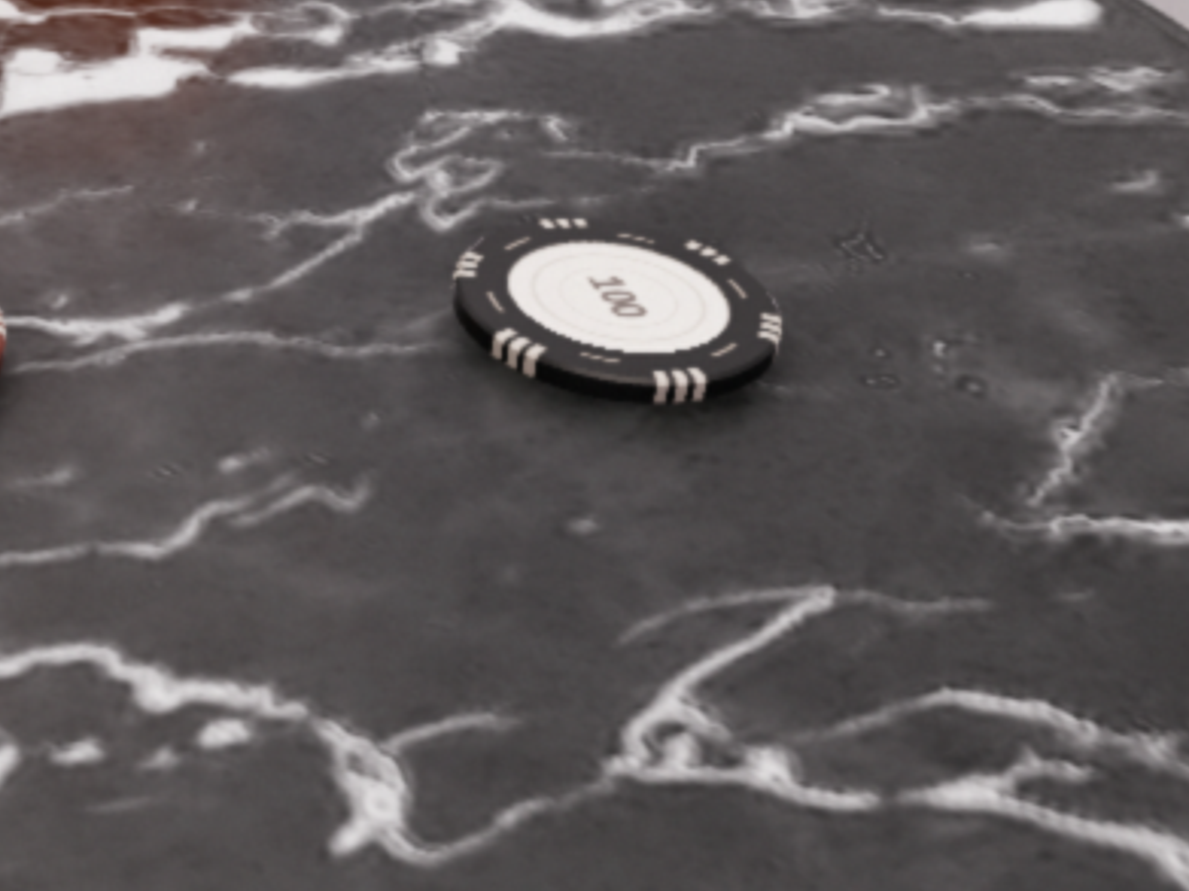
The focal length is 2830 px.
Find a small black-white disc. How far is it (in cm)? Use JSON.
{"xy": [539, 278], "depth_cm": 33.9}
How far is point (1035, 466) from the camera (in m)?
0.322
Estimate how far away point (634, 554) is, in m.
0.296
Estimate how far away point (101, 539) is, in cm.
28.6
